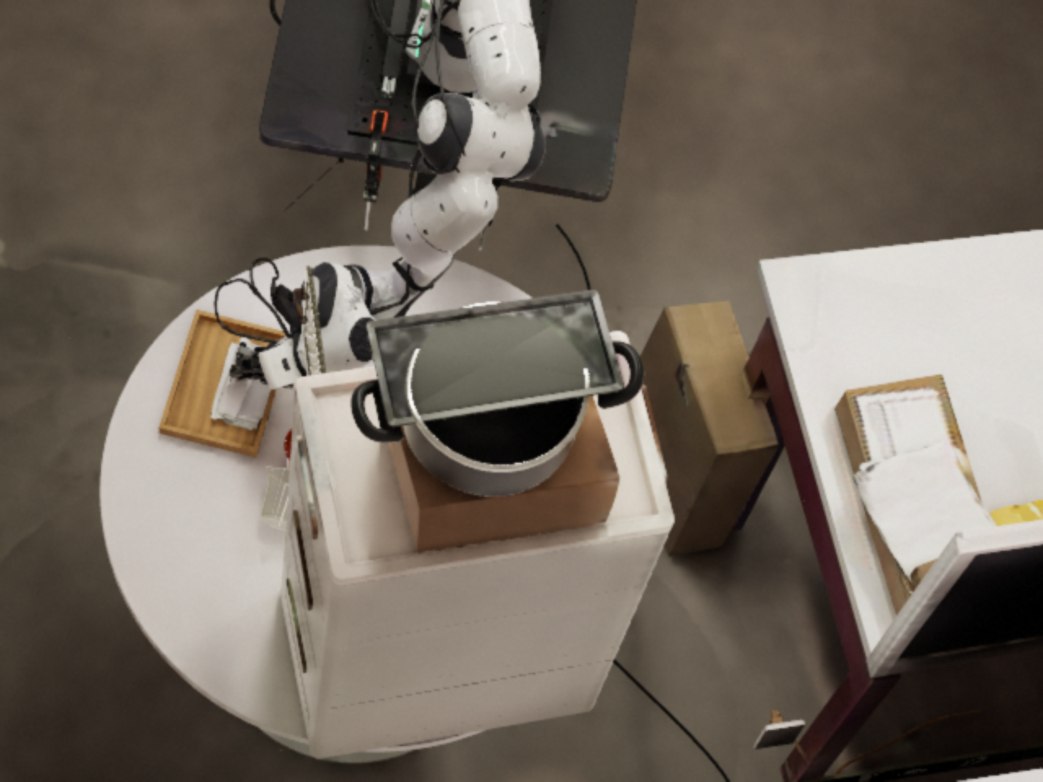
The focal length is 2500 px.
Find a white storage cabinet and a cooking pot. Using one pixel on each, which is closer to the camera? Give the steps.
White storage cabinet: pixel (556, 619), depth ~ 361.6 cm
Cooking pot: pixel (492, 460), depth ~ 320.1 cm
Compare the depths: 320.1 < 361.6
Closer to the camera: cooking pot
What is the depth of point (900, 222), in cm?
542.0
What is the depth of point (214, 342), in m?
4.293
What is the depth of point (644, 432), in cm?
341.5
